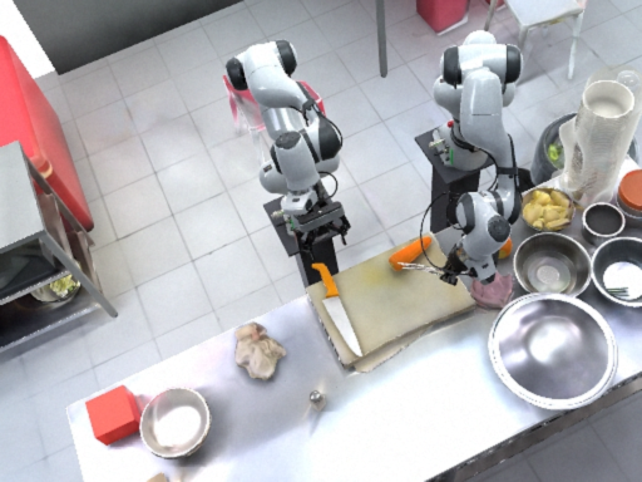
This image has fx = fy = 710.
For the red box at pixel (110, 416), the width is 0.14 m.
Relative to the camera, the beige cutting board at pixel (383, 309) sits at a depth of 2.25 m.
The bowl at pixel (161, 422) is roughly 0.20 m across.
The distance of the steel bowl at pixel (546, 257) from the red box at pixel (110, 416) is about 1.44 m.
